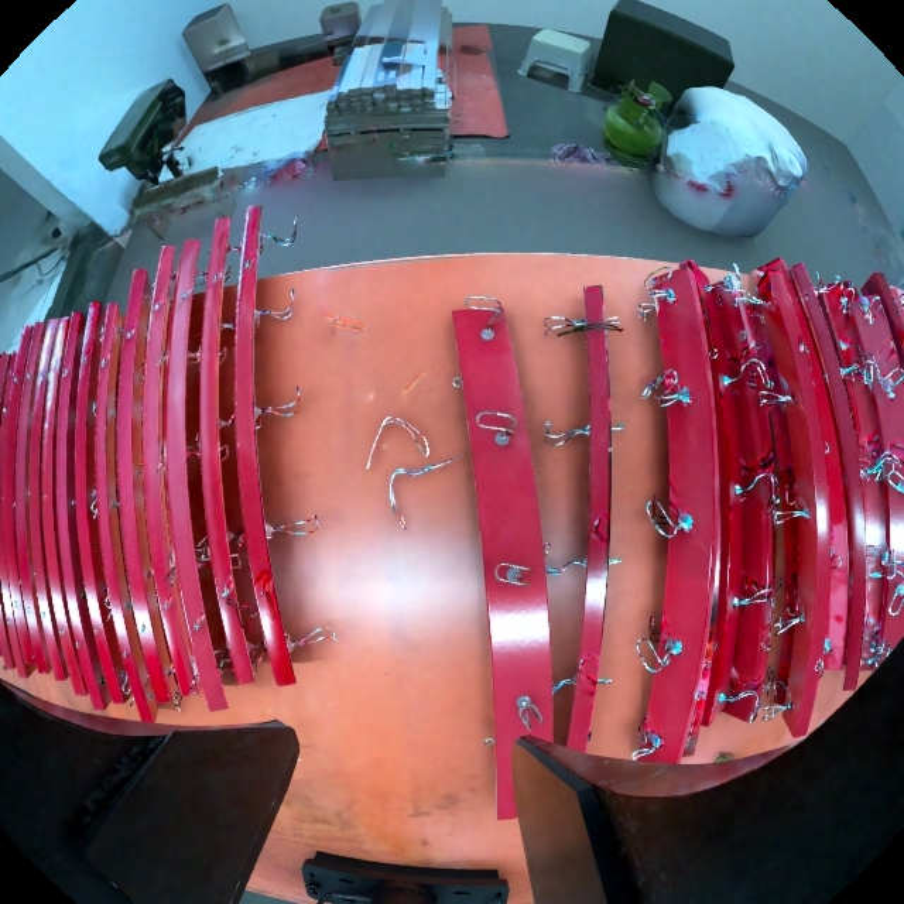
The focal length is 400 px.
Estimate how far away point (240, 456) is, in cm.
25.9
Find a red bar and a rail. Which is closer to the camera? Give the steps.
Red bar: pixel (514, 531), depth ≈ 26.7 cm
Rail: pixel (198, 653), depth ≈ 23.0 cm
Comparison: 23.0 < 26.7
Answer: rail
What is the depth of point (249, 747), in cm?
6.2
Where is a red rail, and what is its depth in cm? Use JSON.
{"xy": [701, 568], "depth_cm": 23.9}
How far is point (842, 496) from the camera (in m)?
0.236
